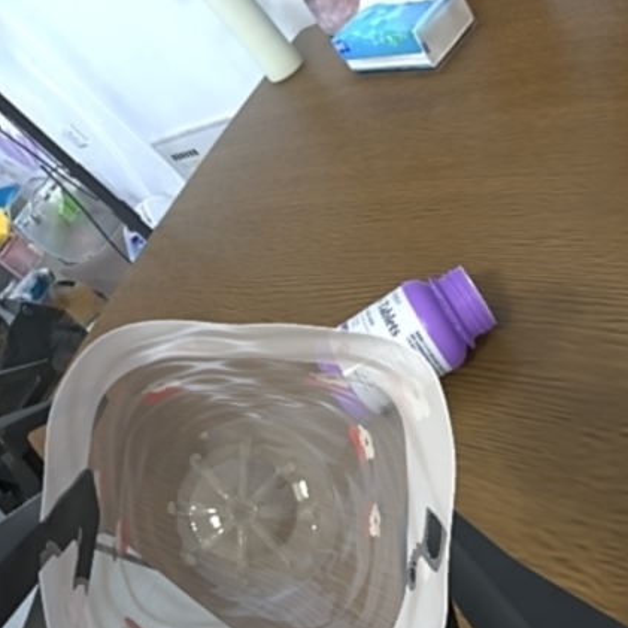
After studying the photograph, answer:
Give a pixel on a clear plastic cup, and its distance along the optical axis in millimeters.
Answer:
[278,607], 139 millimeters

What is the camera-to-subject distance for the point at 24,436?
28.0cm

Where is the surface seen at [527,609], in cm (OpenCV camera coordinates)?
(2.8, 3.7, 5.9)

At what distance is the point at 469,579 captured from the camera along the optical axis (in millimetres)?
73

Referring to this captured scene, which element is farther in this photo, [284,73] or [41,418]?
[284,73]

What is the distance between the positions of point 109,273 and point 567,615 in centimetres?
200.3

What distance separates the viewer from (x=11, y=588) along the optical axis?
60 mm

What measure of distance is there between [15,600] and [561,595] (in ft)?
0.25

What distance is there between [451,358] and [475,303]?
1.30 inches

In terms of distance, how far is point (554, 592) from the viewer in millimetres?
63

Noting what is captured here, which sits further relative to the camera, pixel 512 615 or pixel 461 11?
pixel 461 11

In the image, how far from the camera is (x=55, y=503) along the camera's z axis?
0.260 feet

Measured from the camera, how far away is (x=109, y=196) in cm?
108.6

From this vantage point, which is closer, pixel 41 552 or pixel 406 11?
pixel 41 552

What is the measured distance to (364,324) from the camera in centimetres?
31.0

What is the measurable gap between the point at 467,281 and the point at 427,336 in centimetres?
3.9

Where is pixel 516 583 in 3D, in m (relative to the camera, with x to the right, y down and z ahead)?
(0.028, 0.036, 0.066)

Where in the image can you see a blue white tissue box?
[388, 9]

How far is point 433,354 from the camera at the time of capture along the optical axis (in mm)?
295
